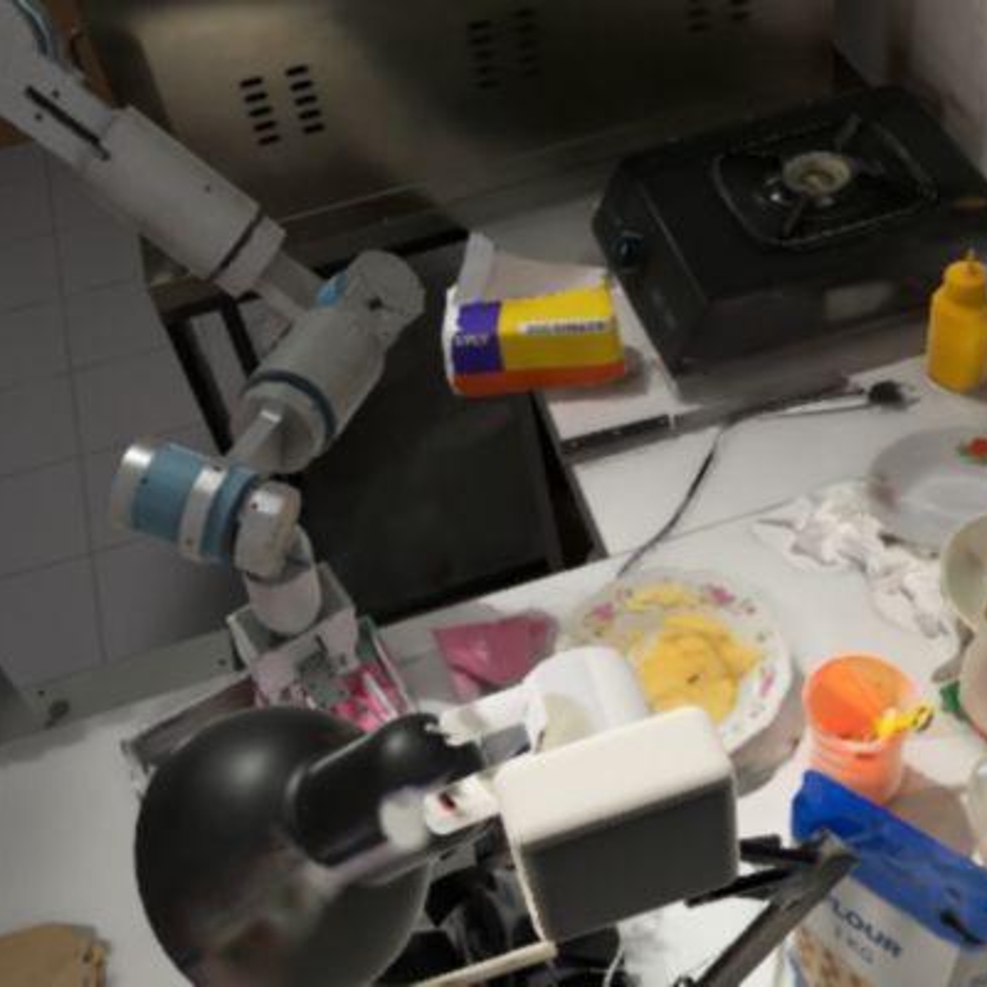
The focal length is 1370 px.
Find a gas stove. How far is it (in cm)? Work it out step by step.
Pixel: (669, 255)
Endpoints: (616, 280), (979, 169)
Size in pixels = sqrt((979 - 616)^2 + (280 - 169)^2) = 380 px
Physical size ≈ 39.4 cm
Distance from the camera = focal length * physical size / size in pixels = 1370 * 39.4 / 380 = 142.0 cm
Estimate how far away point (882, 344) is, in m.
1.440
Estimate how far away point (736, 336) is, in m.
1.389
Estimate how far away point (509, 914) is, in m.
1.016
